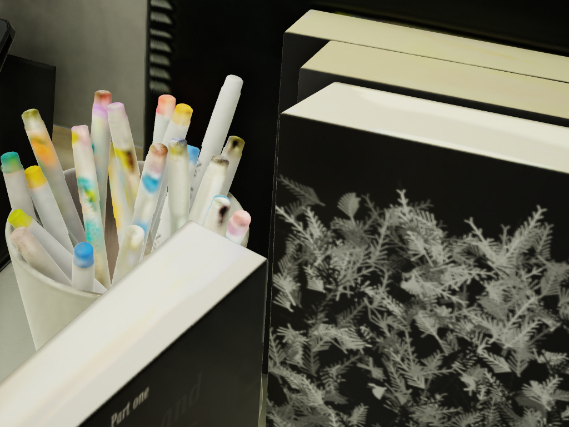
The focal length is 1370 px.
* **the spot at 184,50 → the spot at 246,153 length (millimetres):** 58
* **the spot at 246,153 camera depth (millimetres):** 657
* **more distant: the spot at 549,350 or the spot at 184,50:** spot at 184,50
